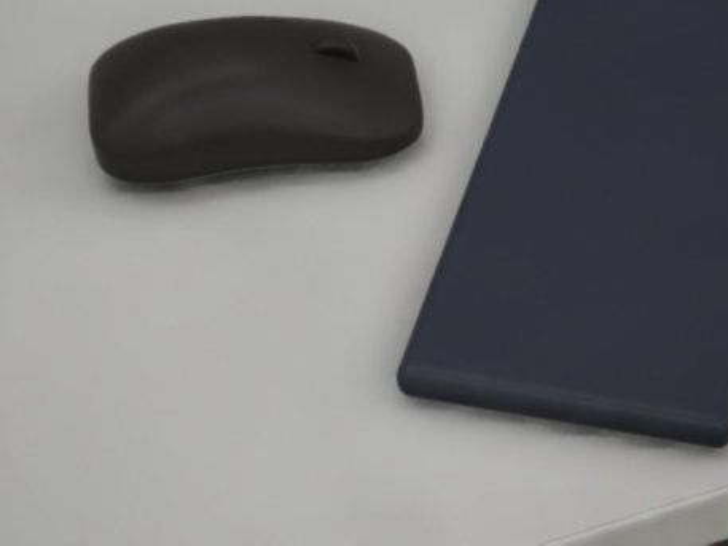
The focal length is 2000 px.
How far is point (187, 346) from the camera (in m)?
0.61
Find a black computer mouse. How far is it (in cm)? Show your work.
Position in the image: (265, 101)
Endpoints: (87, 111), (417, 76)
Size in the image = sqrt((417 - 87)^2 + (111 - 76)^2) = 332 px
True size: about 10.9 cm
Distance from the camera = focal length * true size / size in the image = 2000 * 10.9 / 332 = 65.7 cm
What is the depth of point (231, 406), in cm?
58.8
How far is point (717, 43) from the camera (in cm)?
68.6
